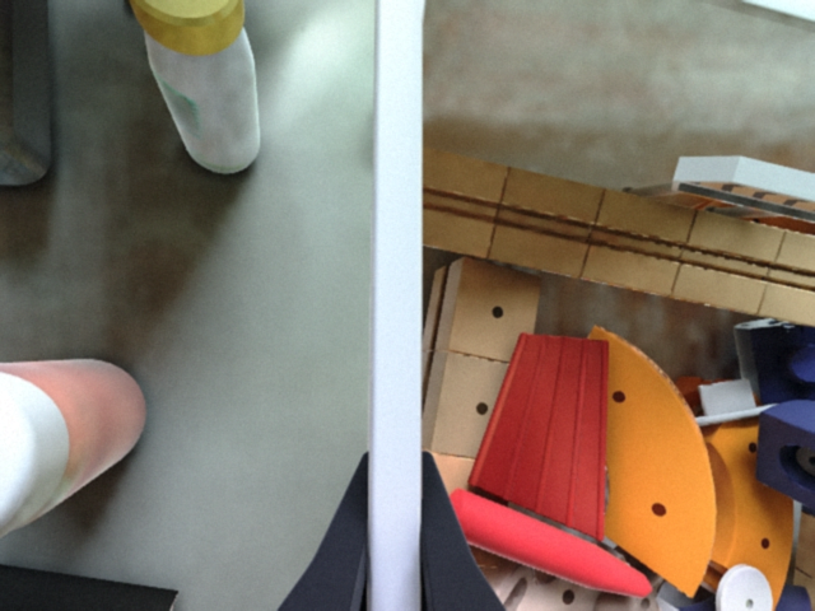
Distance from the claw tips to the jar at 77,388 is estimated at 0.158 m.
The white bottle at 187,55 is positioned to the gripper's left.
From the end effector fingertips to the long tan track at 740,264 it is 0.150 m.
